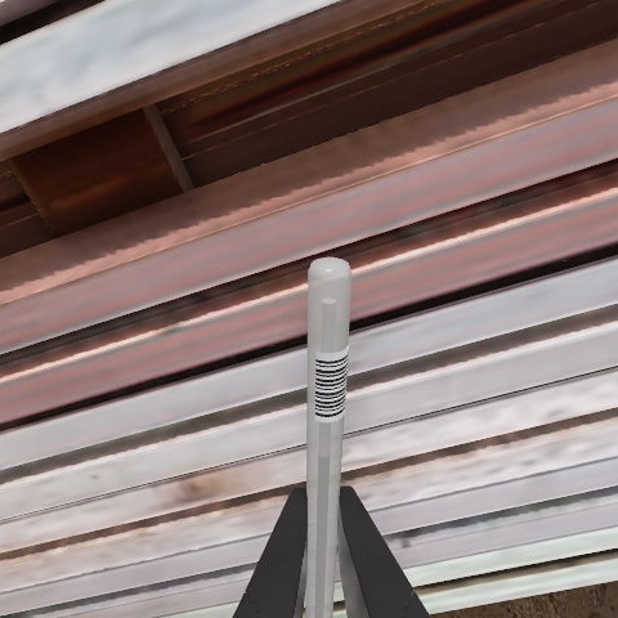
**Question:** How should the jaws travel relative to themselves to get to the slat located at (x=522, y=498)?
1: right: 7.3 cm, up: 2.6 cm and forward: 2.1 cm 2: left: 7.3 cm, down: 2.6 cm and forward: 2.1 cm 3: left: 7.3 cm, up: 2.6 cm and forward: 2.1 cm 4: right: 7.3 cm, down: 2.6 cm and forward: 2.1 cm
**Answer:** 4: right: 7.3 cm, down: 2.6 cm and forward: 2.1 cm

